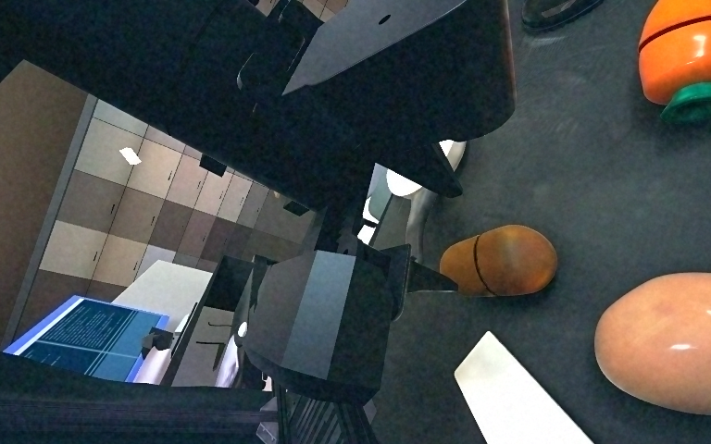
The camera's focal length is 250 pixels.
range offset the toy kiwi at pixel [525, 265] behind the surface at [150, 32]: 0.07m
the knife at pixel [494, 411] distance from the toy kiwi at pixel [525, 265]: 0.10m
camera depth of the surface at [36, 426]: 0.29m
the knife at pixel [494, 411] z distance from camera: 0.16m
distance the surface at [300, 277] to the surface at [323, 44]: 0.07m
